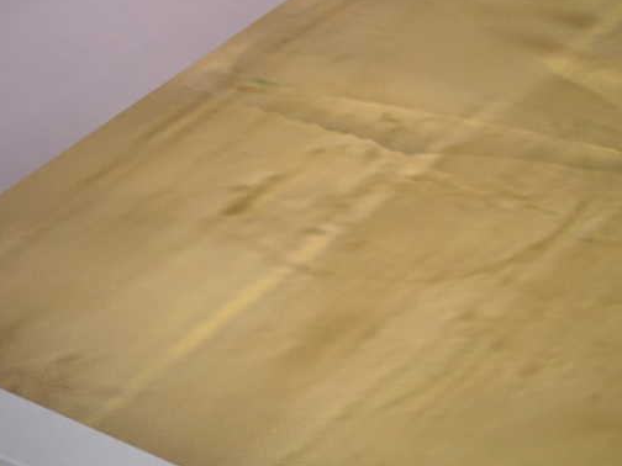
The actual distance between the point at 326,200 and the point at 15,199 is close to 2.1 in.
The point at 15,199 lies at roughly 23.6 in from the camera.
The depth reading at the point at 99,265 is 22.9 in.
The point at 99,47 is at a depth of 31.7 in.
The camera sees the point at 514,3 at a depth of 25.5 in.
